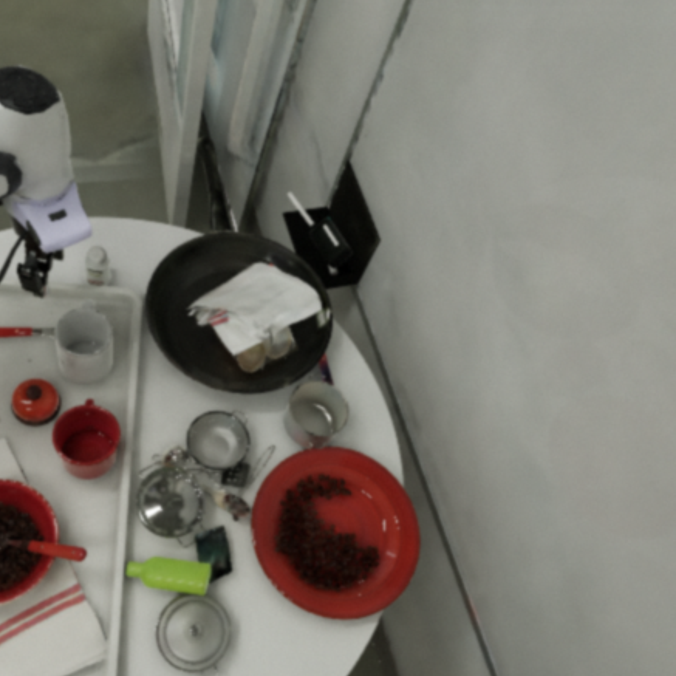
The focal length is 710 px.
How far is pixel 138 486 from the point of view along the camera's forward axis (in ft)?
3.383

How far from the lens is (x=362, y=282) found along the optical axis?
149.1 cm

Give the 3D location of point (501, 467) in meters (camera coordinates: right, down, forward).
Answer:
(0.250, 0.200, 1.113)

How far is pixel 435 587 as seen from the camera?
1.385 meters

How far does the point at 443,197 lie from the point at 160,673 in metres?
0.820

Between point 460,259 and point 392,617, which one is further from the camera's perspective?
point 392,617

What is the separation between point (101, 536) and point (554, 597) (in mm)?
650

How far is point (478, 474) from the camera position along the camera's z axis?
1176mm

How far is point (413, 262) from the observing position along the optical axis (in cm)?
128.3

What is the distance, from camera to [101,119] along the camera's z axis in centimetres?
230.6

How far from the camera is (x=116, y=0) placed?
2.605m

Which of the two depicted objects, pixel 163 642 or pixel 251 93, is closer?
pixel 163 642

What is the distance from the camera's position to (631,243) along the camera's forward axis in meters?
0.825

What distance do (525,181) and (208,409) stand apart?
0.574 m

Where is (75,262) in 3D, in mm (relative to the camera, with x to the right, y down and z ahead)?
(-448, -129, 1189)

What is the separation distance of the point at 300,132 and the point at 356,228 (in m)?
0.390

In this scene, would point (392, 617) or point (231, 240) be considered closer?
point (231, 240)

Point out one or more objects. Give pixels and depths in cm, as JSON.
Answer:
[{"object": "white cloth", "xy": [260, 305], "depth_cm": 112.9}, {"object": "white mug", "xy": [90, 364], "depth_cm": 102.6}, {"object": "red plate", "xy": [379, 501], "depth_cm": 111.6}]
